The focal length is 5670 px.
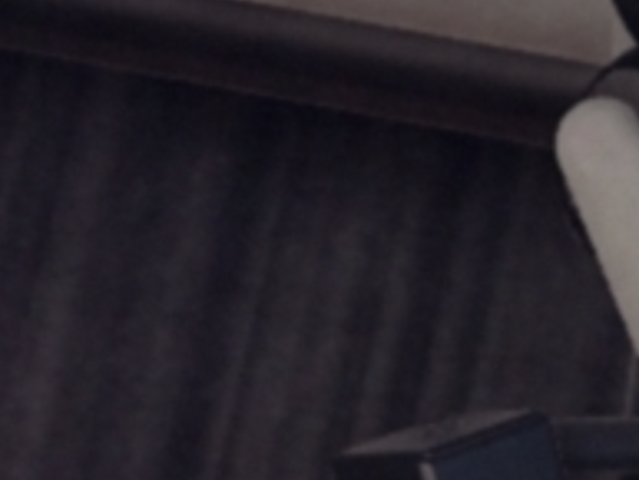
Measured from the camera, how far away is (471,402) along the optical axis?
2.078m

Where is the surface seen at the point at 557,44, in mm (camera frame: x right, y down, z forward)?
(82, -67, 1958)

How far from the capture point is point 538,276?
6.861 ft

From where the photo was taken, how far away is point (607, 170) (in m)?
1.437

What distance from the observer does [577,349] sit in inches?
81.95

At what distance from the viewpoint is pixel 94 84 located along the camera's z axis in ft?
6.972

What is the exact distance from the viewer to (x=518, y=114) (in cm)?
201.6

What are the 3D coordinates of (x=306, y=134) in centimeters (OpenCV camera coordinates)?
(-0.5, -3.9, 211.4)

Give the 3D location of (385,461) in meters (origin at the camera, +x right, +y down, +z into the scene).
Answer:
(0.016, 0.053, 1.367)

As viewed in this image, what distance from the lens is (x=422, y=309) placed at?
2090 millimetres

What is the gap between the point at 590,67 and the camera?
2000 millimetres

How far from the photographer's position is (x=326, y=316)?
2.091m
